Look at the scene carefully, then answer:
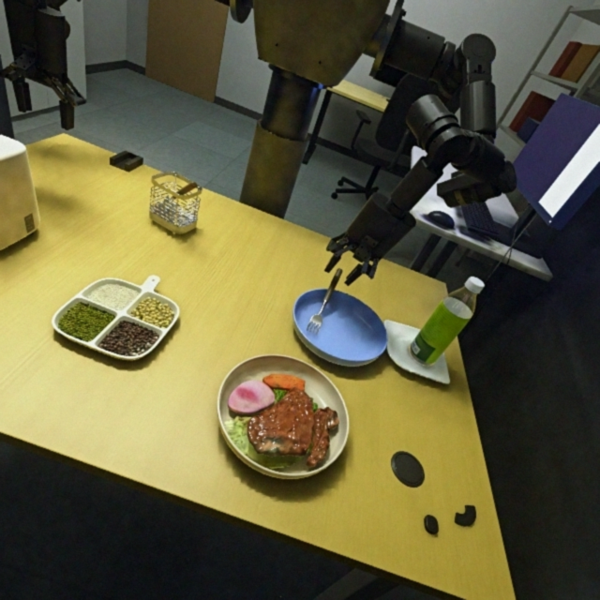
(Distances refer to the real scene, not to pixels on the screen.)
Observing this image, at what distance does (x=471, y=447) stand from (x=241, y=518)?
1.418 ft

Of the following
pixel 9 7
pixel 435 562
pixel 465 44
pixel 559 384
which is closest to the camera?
pixel 435 562

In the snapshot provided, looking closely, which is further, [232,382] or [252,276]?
[252,276]

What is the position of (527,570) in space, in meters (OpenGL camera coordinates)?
(0.584, -0.695, -0.954)

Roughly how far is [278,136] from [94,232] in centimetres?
53.6

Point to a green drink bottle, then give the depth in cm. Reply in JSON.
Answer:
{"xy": [459, 311], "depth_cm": 69.8}

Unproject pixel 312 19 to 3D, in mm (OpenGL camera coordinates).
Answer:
(28, 630, -832)

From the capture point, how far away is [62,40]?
0.675m

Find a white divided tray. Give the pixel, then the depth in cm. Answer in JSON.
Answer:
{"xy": [149, 292], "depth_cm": 68.0}

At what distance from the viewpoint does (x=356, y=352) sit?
754 millimetres

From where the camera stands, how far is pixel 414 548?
1.655 ft

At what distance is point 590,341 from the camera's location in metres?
1.111

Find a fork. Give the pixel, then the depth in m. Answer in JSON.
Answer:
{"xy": [335, 280], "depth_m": 0.836}

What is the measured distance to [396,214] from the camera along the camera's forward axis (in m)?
0.672

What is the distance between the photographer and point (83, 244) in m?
0.749

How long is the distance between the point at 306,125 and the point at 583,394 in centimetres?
109.1

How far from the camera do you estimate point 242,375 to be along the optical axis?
615 millimetres

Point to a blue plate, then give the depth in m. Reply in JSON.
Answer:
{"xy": [357, 335], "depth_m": 0.797}

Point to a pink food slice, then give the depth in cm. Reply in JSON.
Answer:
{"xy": [242, 396], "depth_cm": 57.5}

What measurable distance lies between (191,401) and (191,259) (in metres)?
0.363

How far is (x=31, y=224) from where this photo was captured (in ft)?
2.267

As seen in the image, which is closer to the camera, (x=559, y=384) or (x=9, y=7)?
(x=9, y=7)
